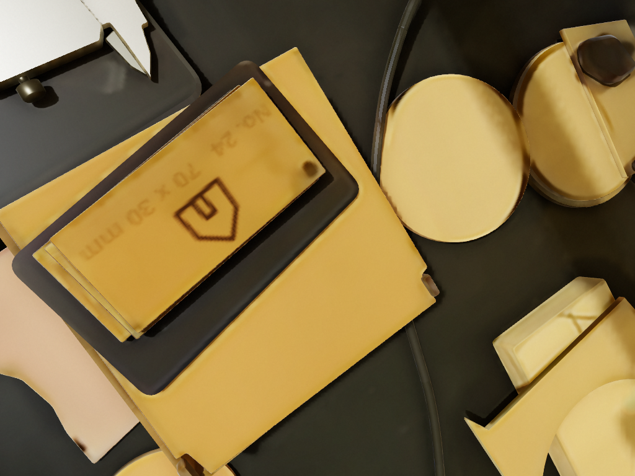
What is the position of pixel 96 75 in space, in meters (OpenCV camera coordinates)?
(-0.071, -0.052, 0.163)

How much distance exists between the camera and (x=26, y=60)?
0.496 feet

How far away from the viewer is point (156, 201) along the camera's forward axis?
0.134 m

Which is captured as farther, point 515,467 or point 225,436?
point 515,467

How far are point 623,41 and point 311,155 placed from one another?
0.180 metres

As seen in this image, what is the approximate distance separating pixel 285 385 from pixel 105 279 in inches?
2.46

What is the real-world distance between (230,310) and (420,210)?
3.80 inches

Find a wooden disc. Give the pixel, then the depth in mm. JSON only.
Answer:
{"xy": [579, 162], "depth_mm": 230}

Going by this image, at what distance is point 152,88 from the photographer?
0.552 ft

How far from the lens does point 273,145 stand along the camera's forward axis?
14.3cm

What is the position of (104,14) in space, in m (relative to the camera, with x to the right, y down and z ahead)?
(-0.067, -0.071, 0.160)

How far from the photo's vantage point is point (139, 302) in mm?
133

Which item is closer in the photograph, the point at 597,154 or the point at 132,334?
the point at 132,334

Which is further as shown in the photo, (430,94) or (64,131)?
(430,94)

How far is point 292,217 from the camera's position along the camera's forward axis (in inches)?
6.09

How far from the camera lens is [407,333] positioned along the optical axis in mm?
211

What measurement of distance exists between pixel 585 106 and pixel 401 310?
14.2 cm

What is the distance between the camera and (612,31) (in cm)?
23.1

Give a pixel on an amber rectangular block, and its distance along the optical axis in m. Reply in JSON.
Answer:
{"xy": [140, 230], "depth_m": 0.133}
